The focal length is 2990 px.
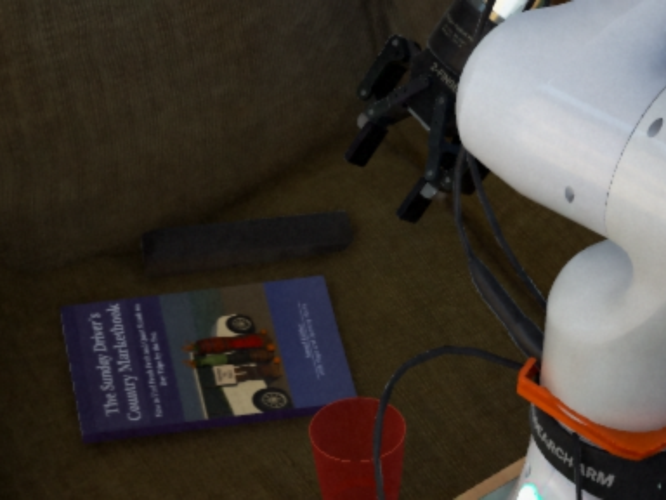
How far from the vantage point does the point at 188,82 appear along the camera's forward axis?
2.529 meters

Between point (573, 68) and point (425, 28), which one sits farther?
point (425, 28)

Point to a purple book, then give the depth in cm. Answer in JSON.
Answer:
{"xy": [179, 337], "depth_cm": 249.8}

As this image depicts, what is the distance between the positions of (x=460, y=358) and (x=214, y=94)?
310mm

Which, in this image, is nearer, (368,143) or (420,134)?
(368,143)

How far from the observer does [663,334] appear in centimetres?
173.0

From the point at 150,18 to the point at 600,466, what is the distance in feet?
2.667

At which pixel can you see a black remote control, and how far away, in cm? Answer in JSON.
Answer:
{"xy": [259, 240], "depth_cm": 258.3}

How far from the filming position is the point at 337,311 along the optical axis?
2538 mm

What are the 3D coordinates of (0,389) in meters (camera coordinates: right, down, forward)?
(-0.274, 0.115, 2.467)

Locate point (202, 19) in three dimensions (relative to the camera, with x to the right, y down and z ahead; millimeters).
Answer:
(-111, -194, 2524)

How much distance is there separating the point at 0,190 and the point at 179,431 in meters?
0.255

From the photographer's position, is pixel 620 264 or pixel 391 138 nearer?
pixel 620 264

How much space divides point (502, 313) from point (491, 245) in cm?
75.9

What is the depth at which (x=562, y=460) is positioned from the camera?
1843mm

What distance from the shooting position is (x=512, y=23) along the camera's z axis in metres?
1.731

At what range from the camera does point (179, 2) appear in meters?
2.508

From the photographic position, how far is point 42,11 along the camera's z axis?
2450mm

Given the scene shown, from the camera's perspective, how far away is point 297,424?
243.8 cm
